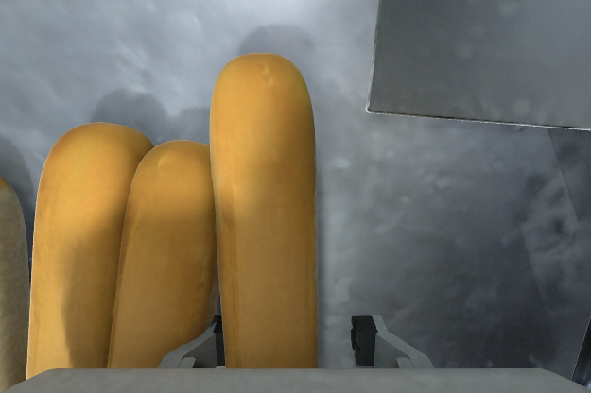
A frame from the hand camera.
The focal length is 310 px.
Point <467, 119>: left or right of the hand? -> I'd say right.
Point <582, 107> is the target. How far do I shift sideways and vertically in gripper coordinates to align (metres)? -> Go 0.139 m right and 0.113 m up.
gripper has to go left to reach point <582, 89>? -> no
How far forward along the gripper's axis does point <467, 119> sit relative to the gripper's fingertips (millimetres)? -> Looks like 8 mm.
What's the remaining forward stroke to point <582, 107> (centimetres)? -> 0.8 cm from the fingertips.
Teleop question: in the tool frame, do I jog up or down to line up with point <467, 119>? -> Move the gripper up.
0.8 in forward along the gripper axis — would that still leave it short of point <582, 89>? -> no
